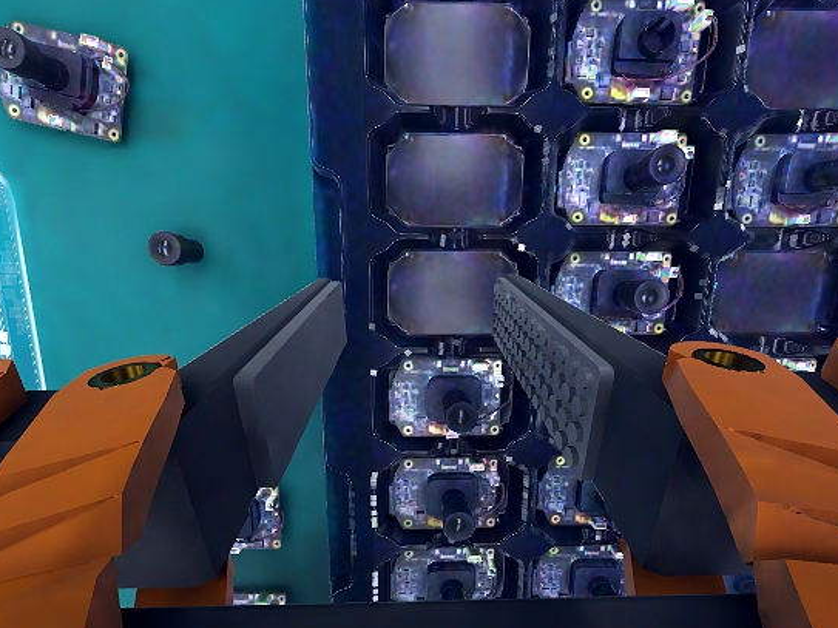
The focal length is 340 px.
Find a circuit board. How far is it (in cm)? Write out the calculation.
Position in the image: (39, 91)
Endpoints: (45, 126), (65, 32)
Span in the image = sqrt((65 - 45)**2 + (126 - 32)**2) = 96 px
Real span ~ 4.0 cm
Depth = focal length * real span / span in the image = 340 * 4.0 / 96 = 14.2 cm
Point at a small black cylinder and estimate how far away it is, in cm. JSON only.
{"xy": [173, 249], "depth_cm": 14.6}
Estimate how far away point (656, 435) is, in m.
0.040
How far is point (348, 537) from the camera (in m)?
0.180
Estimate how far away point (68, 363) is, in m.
0.173
